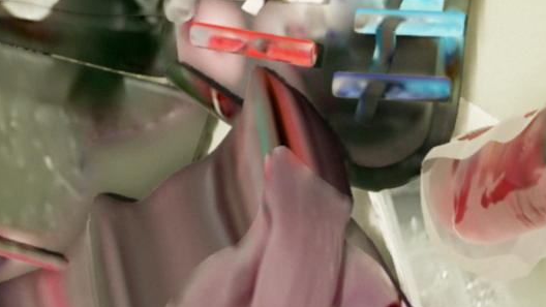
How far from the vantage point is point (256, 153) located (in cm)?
36.0

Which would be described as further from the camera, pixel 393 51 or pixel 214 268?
pixel 393 51

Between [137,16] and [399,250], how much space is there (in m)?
0.17

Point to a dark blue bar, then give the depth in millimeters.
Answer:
(350,85), 371 millimeters

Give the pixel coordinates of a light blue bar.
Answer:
(426,18)

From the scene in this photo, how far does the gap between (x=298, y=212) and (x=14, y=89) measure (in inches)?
6.19

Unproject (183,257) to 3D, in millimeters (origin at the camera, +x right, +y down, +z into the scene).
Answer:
(-37, 43, 354)

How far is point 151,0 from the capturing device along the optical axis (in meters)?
0.42

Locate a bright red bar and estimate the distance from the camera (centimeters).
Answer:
[213,38], 39.5 centimeters

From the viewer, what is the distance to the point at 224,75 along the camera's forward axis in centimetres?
41.1

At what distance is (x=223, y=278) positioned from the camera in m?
0.35

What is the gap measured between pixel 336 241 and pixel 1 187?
16.3cm

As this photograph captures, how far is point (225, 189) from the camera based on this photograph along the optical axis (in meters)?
0.37

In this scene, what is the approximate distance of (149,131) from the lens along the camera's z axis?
1.336 feet

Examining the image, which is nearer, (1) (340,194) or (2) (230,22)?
(1) (340,194)

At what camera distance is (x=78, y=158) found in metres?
0.41

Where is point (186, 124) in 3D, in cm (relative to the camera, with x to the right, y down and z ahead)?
(-4.1, -1.4, 40.7)

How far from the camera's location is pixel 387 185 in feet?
1.25

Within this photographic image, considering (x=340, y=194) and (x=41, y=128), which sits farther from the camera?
(x=41, y=128)

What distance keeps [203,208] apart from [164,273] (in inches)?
1.35
